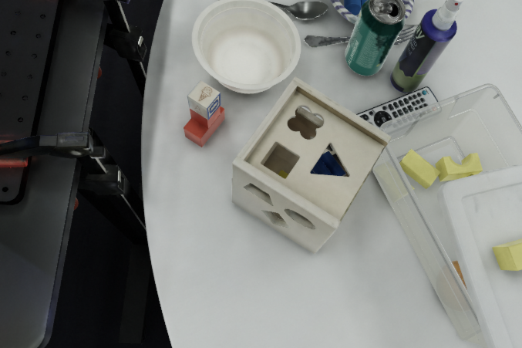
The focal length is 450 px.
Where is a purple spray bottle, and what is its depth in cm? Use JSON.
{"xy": [426, 37], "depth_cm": 61.7}
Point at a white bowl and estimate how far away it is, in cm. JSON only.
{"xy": [264, 42], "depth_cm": 70.8}
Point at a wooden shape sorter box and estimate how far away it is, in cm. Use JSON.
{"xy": [294, 139], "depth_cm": 53.8}
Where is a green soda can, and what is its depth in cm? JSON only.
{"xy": [385, 23], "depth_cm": 62.1}
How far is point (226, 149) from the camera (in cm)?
65.9
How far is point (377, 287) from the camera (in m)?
0.643
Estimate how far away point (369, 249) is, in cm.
65.7
